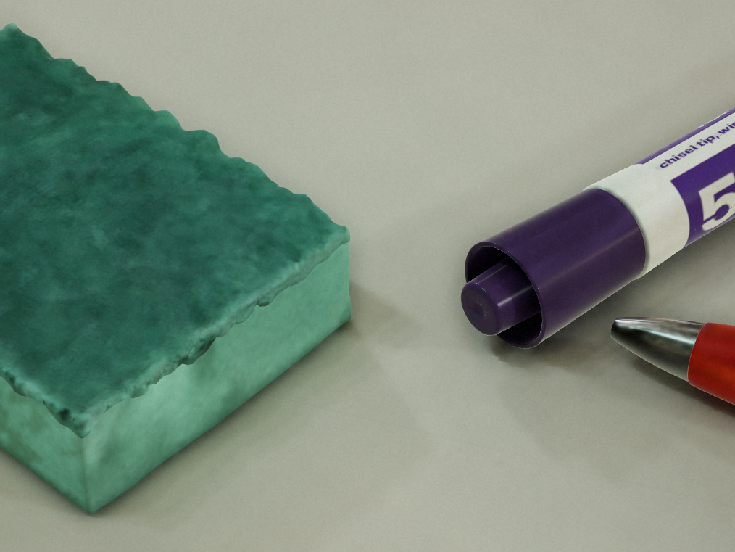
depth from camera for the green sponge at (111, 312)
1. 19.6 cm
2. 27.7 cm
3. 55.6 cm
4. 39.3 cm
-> 4
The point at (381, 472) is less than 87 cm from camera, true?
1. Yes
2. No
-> 1
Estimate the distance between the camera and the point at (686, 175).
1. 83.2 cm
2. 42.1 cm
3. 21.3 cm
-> 2
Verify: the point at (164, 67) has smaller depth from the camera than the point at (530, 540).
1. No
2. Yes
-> 1
